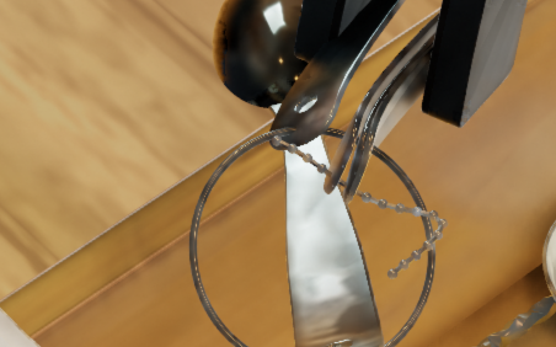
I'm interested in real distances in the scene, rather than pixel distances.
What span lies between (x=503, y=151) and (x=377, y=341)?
0.820 ft

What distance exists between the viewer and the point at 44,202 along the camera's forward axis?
156.3cm

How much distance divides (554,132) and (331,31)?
0.22 m

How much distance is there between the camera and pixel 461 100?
19.80 inches

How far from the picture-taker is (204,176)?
0.65 m

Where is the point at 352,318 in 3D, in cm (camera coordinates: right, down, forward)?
(1.0, 2.0, 47.4)

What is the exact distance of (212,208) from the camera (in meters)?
0.65

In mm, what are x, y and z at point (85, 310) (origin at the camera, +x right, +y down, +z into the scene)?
(-36, 26, 636)

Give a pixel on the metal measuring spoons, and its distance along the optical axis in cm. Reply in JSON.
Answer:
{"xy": [255, 51], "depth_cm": 54.4}

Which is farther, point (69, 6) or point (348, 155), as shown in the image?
point (69, 6)

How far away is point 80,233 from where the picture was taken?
155.0cm

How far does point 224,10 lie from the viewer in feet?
1.84

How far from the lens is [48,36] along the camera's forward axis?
1.63 m

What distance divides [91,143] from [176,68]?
61mm

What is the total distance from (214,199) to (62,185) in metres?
0.92

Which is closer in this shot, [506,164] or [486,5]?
[486,5]

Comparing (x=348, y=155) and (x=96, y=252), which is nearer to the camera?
(x=348, y=155)

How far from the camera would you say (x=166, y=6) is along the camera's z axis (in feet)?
5.38
